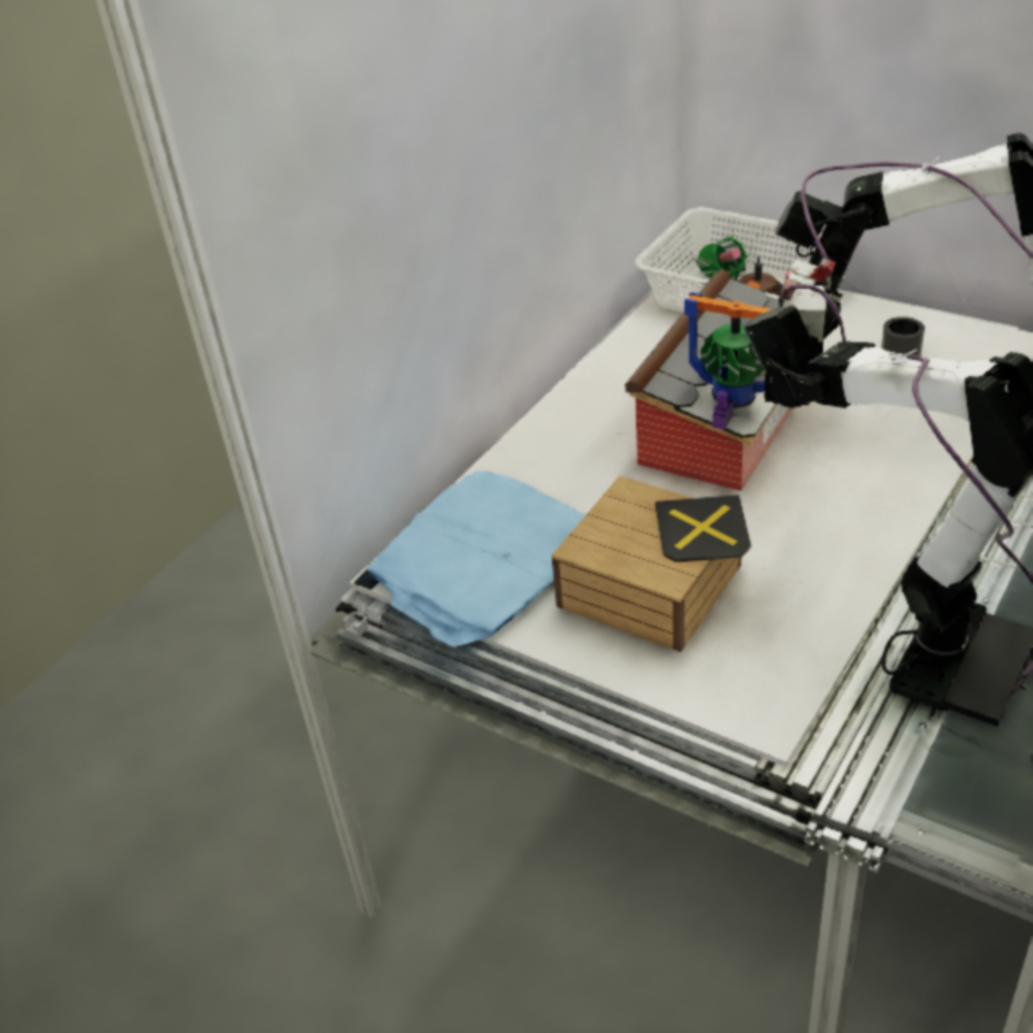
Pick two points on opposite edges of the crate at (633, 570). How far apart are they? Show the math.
Actual span ≈ 22.2 cm
Edge pixels: (581, 521), (710, 610)
Apparent span = √((710 - 581)² + (610 - 521)²) = 157 px
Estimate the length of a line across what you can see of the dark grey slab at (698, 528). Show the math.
Actual span ≈ 12.4 cm
Edge pixels: (658, 532), (747, 525)
Apparent span = √((747 - 658)² + (532 - 525)²) = 89 px
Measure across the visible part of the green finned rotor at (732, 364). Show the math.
Actual span ≈ 9.4 cm
Edge pixels: (715, 329), (743, 385)
Apparent span = √((743 - 715)² + (385 - 329)²) = 63 px
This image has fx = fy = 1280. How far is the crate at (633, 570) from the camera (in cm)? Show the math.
Depth = focal length × actual span / apparent span = 1280 × 22.2 / 157 = 181.0 cm
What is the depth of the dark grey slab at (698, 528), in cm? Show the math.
Depth = focal length × actual span / apparent span = 1280 × 12.4 / 89 = 178.3 cm
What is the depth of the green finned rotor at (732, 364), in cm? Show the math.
Depth = focal length × actual span / apparent span = 1280 × 9.4 / 63 = 191.0 cm
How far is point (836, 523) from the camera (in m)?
1.94
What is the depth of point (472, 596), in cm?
184.5
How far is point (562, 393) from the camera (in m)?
2.27
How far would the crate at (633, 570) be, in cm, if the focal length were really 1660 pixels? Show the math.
Depth = focal length × actual span / apparent span = 1660 × 22.2 / 157 = 234.7 cm
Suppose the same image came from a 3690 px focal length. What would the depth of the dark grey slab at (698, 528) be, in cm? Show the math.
Depth = focal length × actual span / apparent span = 3690 × 12.4 / 89 = 514.1 cm
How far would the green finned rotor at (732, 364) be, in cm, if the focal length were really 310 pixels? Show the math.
Depth = focal length × actual span / apparent span = 310 × 9.4 / 63 = 46.3 cm
